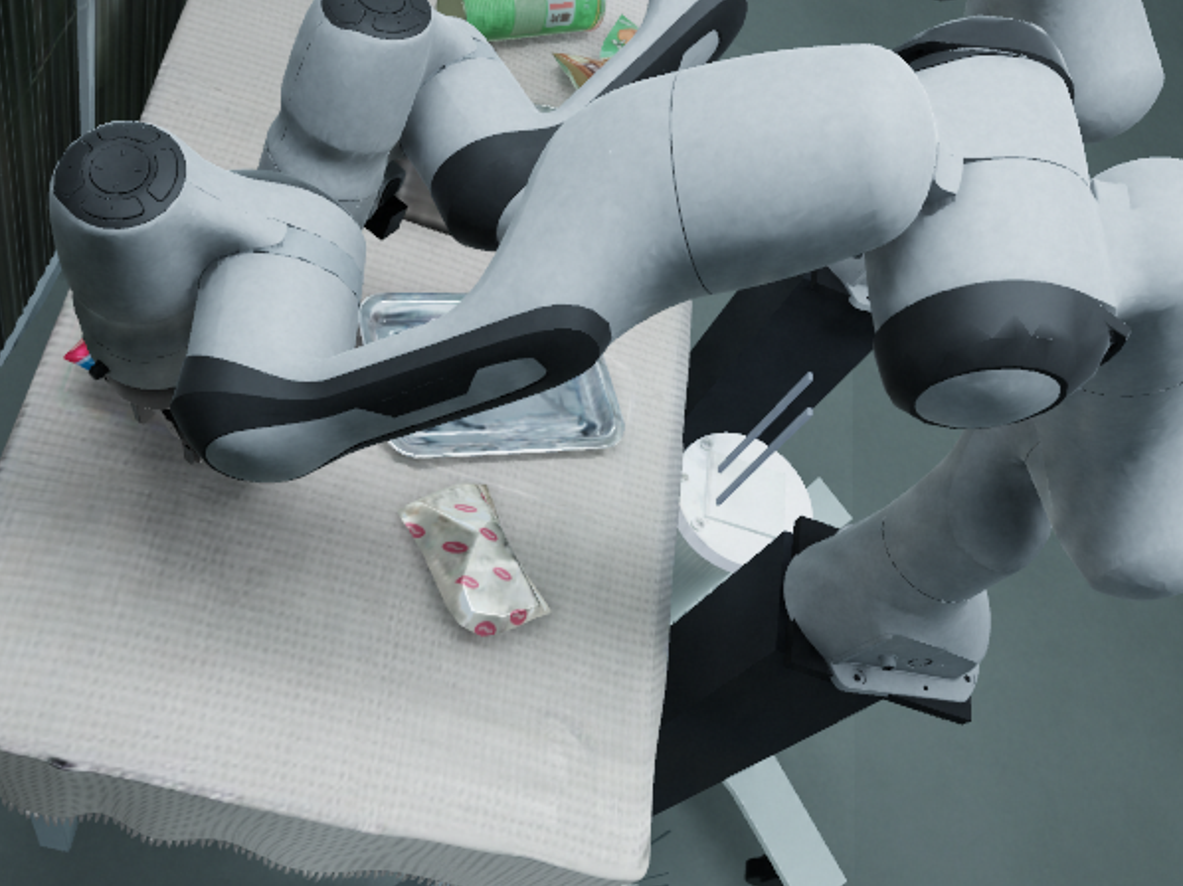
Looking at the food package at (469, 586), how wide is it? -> 7.4 cm
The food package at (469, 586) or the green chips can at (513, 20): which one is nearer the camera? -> the food package
